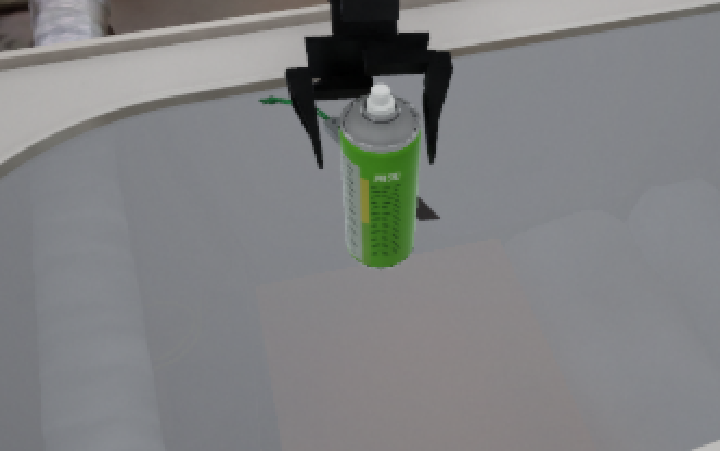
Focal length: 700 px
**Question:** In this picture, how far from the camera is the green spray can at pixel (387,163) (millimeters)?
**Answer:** 541 mm

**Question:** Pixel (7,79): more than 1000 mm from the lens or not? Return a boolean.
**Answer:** false

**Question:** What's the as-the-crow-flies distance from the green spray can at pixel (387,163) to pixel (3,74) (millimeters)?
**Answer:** 518 mm

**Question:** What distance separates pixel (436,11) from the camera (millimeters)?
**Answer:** 899 mm

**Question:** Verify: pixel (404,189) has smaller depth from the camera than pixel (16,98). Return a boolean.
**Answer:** true

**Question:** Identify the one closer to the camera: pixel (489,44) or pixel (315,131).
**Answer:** pixel (315,131)

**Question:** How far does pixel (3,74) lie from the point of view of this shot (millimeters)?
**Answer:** 827 mm

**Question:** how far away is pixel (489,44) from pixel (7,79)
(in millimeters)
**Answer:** 549 mm

